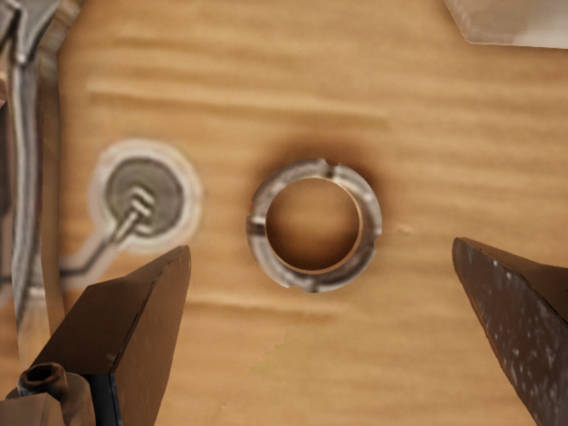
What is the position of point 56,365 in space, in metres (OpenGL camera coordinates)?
(-0.027, -0.018, -0.066)

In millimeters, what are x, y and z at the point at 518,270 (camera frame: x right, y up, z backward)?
(41, -10, -97)

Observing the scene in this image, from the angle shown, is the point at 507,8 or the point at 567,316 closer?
the point at 567,316

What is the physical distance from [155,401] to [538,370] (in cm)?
6.3

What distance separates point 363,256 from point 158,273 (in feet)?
0.234

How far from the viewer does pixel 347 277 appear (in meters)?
0.157

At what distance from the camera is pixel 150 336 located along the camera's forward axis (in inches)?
3.57

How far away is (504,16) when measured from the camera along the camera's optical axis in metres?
0.154

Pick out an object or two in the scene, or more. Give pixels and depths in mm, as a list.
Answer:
- notched metal ring (294,171): 155 mm

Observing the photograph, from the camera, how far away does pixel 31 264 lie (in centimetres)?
15.4

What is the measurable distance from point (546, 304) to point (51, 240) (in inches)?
5.15

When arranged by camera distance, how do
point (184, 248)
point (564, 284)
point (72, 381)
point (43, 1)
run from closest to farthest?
point (72, 381), point (564, 284), point (184, 248), point (43, 1)

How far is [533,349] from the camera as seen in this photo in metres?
0.089

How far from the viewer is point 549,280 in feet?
0.303

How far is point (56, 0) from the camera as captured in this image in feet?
0.494

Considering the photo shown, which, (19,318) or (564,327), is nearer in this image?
(564,327)

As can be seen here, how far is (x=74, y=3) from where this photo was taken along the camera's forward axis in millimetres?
155

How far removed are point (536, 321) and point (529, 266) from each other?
1.4cm
